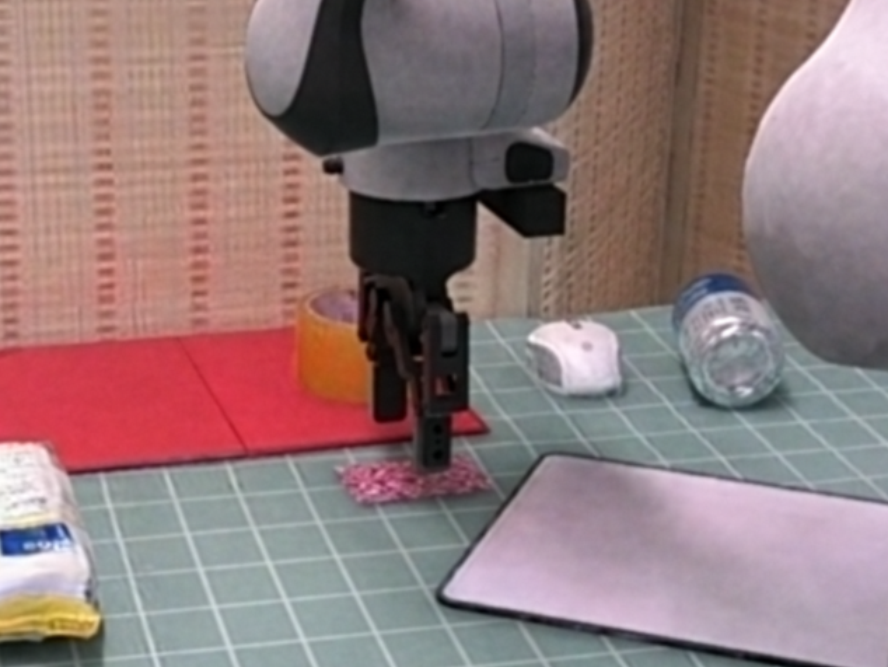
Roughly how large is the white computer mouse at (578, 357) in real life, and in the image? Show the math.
True size ~ 6.8 cm
Endpoints: (526, 357), (621, 357)
Size in pixels = 621 - 526 = 95 px
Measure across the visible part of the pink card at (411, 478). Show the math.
True size ~ 8.7 cm
Endpoints: (344, 486), (481, 471)
Size in pixels = sqrt((481 - 344)**2 + (486 - 471)**2) = 138 px
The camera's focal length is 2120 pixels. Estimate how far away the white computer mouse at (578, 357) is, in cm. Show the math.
Depth = focal length * true size / size in pixels = 2120 * 6.8 / 95 = 151.7 cm
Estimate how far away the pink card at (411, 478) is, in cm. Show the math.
Depth = focal length * true size / size in pixels = 2120 * 8.7 / 138 = 133.7 cm
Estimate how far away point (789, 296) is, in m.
0.638
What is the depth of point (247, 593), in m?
1.148
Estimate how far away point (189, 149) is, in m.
1.489
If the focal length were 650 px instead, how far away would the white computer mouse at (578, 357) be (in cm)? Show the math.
Depth = focal length * true size / size in pixels = 650 * 6.8 / 95 = 46.5 cm
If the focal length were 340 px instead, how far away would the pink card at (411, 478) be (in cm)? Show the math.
Depth = focal length * true size / size in pixels = 340 * 8.7 / 138 = 21.4 cm
